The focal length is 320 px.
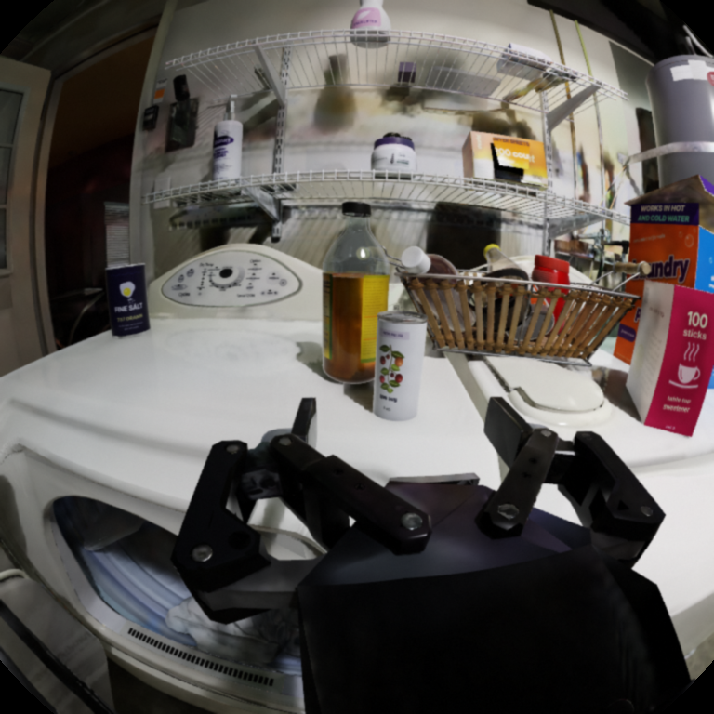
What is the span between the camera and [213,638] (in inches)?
18.11

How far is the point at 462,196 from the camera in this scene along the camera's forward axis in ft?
2.83

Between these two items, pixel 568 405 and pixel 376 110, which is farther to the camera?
pixel 376 110

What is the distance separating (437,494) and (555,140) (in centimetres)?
121.5

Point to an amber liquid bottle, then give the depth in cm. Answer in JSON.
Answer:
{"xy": [348, 347], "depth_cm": 32.3}

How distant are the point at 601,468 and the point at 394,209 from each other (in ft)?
3.05

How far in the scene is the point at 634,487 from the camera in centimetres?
7.2

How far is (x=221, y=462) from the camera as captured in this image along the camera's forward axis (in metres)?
0.10

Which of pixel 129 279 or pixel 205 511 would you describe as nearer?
pixel 205 511

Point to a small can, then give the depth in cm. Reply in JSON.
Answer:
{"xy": [402, 396], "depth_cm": 25.8}

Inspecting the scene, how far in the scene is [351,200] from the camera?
34.70 inches

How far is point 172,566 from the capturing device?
0.60 metres

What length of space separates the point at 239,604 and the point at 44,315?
1931 mm

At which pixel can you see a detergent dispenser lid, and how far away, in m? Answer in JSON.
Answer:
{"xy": [564, 398], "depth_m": 0.274}

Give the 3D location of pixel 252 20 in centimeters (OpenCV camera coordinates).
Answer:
(-37.2, -119.5, 65.2)

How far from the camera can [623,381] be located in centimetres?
33.5

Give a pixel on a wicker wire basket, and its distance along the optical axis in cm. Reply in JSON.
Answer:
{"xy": [548, 341], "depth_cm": 36.4}

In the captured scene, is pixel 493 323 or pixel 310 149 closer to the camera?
pixel 493 323

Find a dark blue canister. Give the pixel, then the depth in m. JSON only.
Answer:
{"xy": [135, 319], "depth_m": 0.503}

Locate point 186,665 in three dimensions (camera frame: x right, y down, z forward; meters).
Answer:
(-0.283, 0.511, 0.304)

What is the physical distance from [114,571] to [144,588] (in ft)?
0.28

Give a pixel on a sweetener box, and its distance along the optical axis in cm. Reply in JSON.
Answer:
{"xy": [659, 363], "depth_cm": 21.9}

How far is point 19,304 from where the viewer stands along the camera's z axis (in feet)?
3.00
